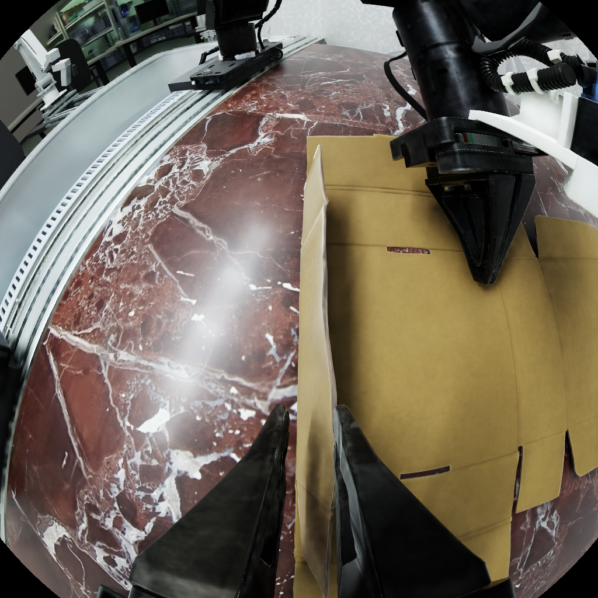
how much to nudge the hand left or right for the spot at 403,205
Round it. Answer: 7 centimetres to the right
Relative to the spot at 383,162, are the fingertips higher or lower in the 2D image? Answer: lower
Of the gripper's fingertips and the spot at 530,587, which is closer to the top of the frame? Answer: the gripper's fingertips
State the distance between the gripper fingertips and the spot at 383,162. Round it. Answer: ~19 centimetres
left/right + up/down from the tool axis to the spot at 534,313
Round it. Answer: 17 centimetres to the right, 1 centimetre up
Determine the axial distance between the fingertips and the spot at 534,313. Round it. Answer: ~6 centimetres
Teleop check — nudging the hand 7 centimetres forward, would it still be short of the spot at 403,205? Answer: yes
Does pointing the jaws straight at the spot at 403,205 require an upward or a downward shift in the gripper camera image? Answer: up
